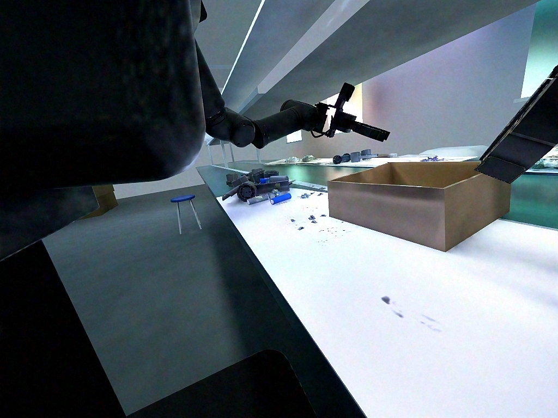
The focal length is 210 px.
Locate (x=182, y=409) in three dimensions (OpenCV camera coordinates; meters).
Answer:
(-0.237, 0.490, 0.515)

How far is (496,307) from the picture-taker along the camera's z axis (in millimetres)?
177

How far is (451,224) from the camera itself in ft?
0.87

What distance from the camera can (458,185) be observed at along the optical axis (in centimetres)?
26.4

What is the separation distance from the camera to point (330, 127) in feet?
2.38

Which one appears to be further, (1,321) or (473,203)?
(473,203)

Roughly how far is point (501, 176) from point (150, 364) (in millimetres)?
1372

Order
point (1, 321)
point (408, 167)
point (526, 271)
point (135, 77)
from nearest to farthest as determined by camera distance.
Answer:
point (135, 77), point (1, 321), point (526, 271), point (408, 167)

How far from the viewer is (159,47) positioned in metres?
0.11

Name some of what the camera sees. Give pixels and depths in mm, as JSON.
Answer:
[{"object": "cardboard box", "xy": [437, 192], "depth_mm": 258}]

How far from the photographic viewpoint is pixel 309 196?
0.64 m

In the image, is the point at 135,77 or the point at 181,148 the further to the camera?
the point at 181,148

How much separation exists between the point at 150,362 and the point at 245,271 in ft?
2.59

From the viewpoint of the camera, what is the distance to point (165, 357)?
101.8cm

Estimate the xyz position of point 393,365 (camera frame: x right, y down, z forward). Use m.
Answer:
(0.078, 0.107, 0.143)

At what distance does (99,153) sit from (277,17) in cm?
82.8

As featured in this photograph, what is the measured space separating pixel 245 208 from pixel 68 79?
20.26 inches

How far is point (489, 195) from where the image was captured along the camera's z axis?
310 millimetres
